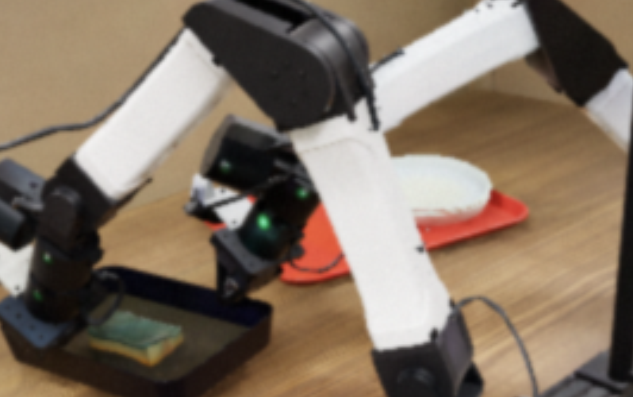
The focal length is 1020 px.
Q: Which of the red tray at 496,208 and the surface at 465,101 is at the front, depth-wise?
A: Of the red tray at 496,208 and the surface at 465,101, nearest the camera position is the red tray at 496,208.
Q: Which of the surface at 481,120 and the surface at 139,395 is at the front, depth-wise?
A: Of the surface at 481,120 and the surface at 139,395, nearest the camera position is the surface at 139,395.
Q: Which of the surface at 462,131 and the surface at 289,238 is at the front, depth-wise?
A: Of the surface at 462,131 and the surface at 289,238, nearest the camera position is the surface at 289,238.
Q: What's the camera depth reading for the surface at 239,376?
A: Looking through the camera, the surface at 239,376 is about 1.09 m away.
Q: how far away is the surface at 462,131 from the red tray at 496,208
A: A string stretched from the red tray at 496,208 to the surface at 462,131 would measure 0.35 m.
